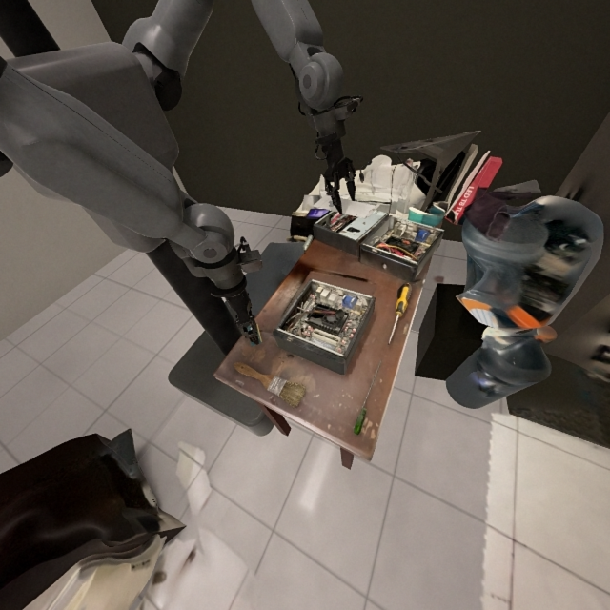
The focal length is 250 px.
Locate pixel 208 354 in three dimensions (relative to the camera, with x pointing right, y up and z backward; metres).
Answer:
(-0.520, -0.264, -1.322)

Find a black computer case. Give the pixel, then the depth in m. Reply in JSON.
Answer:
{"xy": [341, 337], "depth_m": 0.634}

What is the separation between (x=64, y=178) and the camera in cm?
25.7

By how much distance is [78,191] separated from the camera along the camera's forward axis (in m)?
0.271

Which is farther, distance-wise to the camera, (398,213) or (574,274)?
(398,213)

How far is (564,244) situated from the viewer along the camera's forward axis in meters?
0.656

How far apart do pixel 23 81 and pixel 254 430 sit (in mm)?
1180

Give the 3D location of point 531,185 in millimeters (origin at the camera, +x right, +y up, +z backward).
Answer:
(750, 397, -815)

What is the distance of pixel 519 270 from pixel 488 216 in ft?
0.607

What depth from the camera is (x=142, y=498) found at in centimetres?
104.4

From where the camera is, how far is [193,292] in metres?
0.868

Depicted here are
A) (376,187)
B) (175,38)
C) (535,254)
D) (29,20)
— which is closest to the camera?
(29,20)

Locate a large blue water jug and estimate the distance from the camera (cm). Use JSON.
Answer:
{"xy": [529, 249], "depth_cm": 67.8}

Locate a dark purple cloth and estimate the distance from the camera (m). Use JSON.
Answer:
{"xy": [478, 212], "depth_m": 0.790}

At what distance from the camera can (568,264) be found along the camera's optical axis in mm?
687

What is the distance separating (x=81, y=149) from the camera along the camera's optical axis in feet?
0.803

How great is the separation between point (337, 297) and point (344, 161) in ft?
1.212

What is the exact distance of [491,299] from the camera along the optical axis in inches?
32.10

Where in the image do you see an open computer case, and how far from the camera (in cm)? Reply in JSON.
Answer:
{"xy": [324, 230], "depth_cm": 88.0}

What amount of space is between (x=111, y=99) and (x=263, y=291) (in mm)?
818

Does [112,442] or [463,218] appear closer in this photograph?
[463,218]
